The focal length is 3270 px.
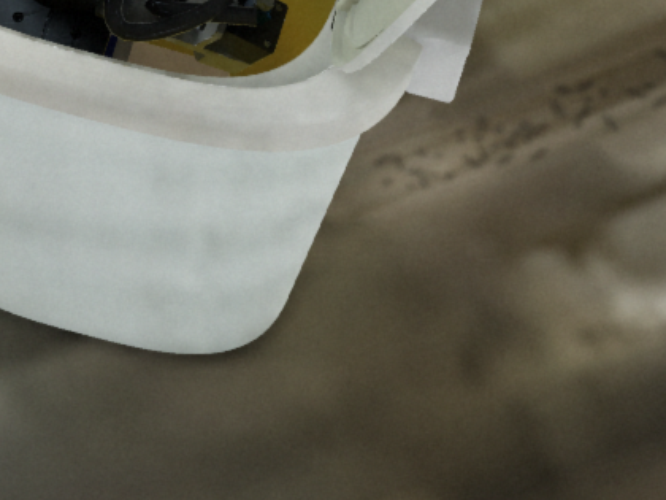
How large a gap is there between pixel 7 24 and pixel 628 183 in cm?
49.9

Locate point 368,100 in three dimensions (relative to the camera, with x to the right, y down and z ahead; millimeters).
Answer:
(17, -72, 1584)

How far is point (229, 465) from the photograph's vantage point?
1931 millimetres

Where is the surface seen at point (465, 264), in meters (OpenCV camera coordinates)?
(0.080, 0.009, 1.988)

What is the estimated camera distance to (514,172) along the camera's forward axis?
2.011m

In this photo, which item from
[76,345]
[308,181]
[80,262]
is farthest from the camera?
[76,345]

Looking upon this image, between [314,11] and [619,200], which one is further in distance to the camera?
[619,200]

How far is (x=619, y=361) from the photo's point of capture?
1.973 metres

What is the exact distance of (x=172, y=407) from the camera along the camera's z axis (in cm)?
194.2

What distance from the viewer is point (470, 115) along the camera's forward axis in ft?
6.636

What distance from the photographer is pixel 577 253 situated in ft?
6.548

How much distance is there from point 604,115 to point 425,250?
0.145 meters

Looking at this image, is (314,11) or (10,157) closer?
(10,157)

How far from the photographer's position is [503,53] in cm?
203.9

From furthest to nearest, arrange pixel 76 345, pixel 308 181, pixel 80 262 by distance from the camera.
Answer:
1. pixel 76 345
2. pixel 80 262
3. pixel 308 181

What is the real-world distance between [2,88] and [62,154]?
0.095 metres

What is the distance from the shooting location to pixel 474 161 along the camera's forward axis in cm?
201.2

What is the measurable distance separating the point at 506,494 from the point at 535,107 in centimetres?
25.0

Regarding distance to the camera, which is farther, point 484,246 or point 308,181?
point 484,246

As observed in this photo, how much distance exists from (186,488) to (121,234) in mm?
214

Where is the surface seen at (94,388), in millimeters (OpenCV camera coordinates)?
(-142, 82, 1942)

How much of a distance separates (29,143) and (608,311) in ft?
1.475

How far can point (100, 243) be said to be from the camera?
1.795 meters
